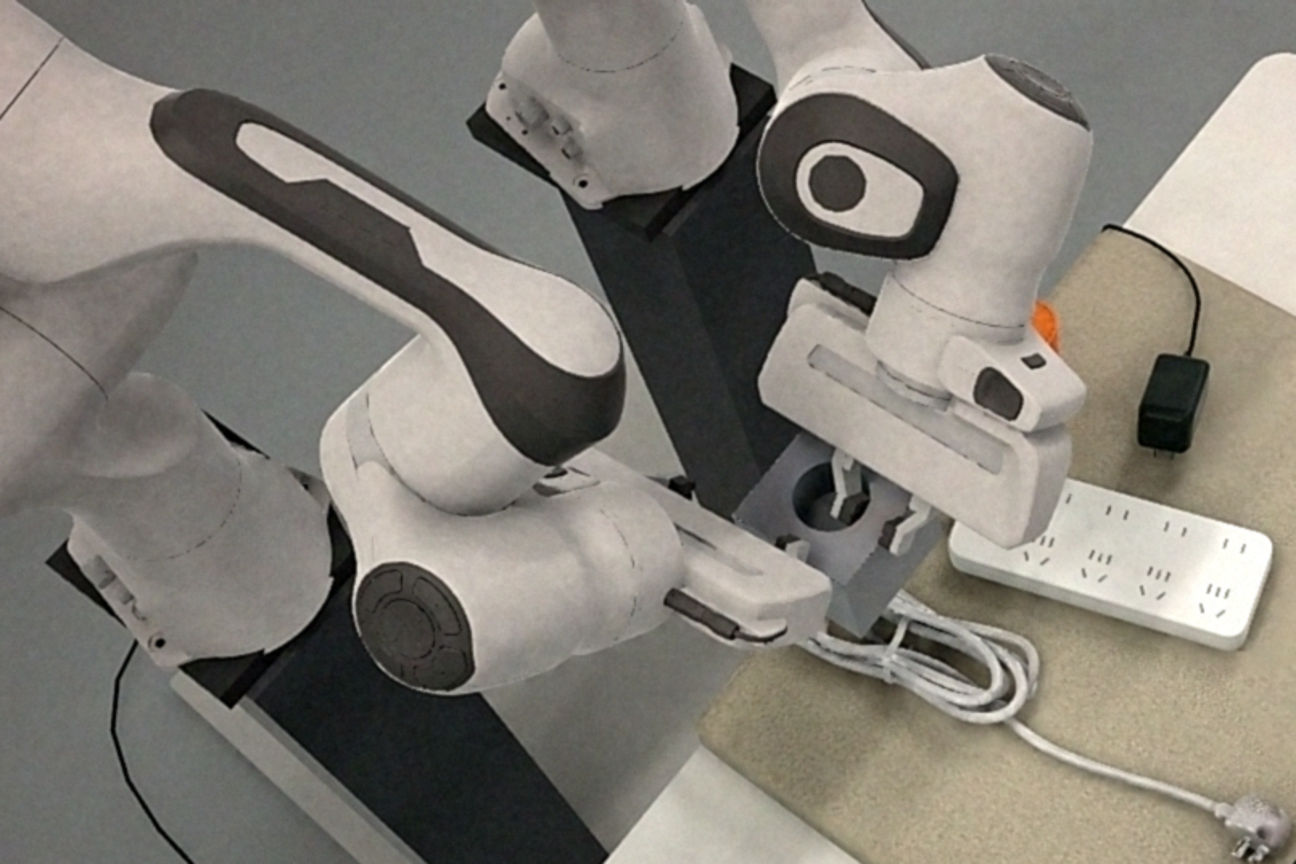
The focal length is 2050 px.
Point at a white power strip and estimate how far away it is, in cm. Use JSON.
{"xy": [1150, 552], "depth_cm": 142.5}
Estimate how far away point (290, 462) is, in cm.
254.6
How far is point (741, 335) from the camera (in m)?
1.868
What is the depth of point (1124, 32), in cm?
266.1
